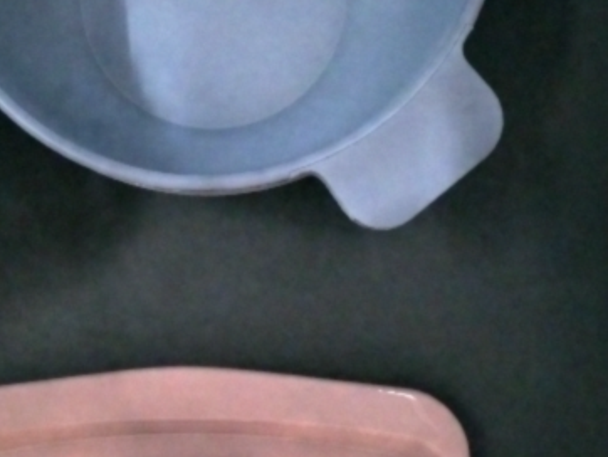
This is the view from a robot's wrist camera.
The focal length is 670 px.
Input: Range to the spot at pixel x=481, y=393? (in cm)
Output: 18.8cm
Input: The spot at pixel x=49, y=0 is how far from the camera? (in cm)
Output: 17.5cm
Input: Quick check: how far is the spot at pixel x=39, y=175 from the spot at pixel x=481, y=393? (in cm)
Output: 13.7cm
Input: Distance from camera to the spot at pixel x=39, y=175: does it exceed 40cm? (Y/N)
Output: N
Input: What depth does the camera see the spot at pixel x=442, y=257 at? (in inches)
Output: 7.5in
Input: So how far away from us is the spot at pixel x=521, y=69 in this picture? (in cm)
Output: 19.6cm
